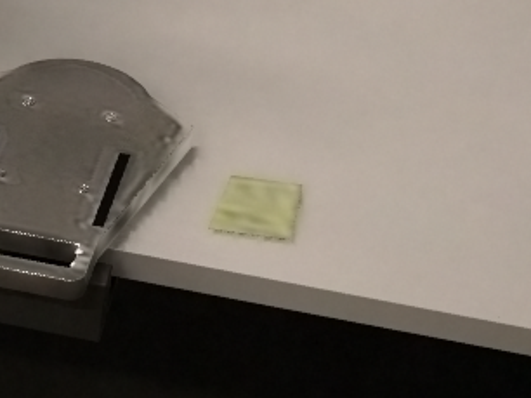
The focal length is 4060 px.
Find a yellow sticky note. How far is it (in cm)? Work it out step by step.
Pixel: (262, 209)
Opposite edges: (220, 201), (296, 212)
Span in the image = √((296 - 220)² + (212 - 201)²) = 77 px
Real span ≈ 6.1 cm
Distance = focal length × real span / span in the image = 4060 × 6.1 / 77 = 321.6 cm
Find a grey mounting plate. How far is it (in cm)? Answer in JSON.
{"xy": [58, 157], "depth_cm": 324.4}
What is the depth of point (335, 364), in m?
4.120
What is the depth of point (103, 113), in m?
3.293
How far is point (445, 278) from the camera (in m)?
3.208
